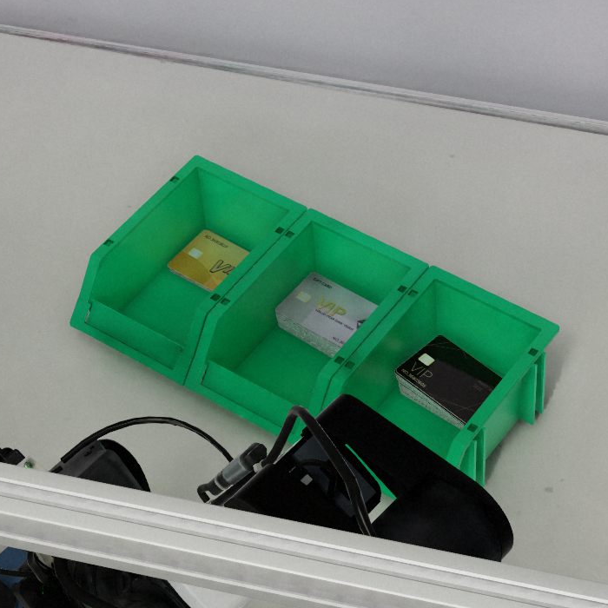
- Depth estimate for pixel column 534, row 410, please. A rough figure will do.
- approx. 1.6 m
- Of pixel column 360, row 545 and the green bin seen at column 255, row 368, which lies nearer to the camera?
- pixel column 360, row 545
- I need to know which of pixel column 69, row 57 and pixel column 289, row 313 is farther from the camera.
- pixel column 69, row 57
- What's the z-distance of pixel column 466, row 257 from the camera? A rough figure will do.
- approx. 1.7 m
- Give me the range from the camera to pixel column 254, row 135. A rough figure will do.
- approx. 1.8 m
